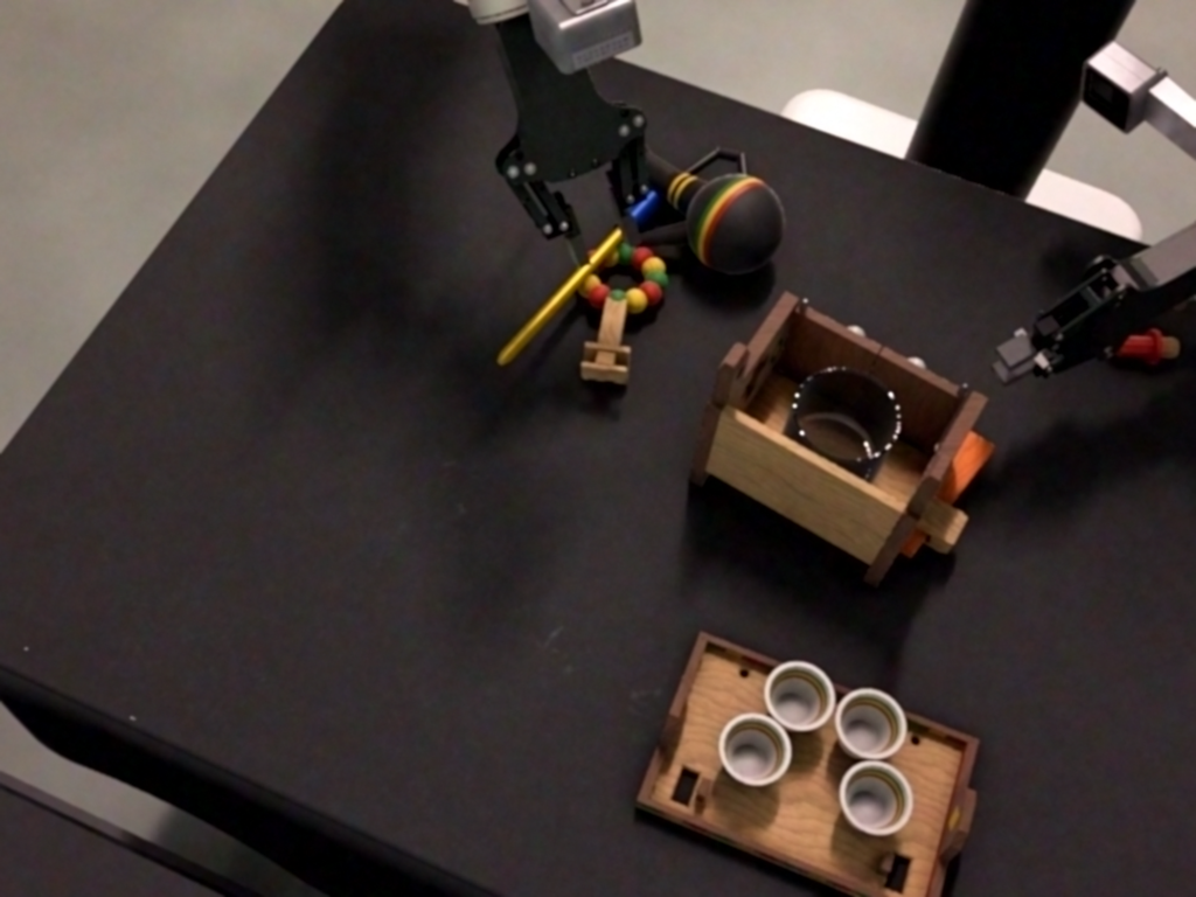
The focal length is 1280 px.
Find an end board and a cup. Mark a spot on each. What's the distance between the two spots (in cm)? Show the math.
End board: pixel (923, 496), depth ≈ 69.5 cm
Cup: pixel (788, 685), depth ≈ 74.3 cm
Difference across the image ≈ 12.9 cm
Depth difference = 74.3 − 69.5 = 4.8 cm
Distance = √(difference across the image² + depth difference²) = √(12.9² + 4.8²) = 13.8 cm
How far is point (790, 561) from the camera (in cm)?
80.2
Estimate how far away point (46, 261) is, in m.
1.78
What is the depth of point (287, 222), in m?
0.91
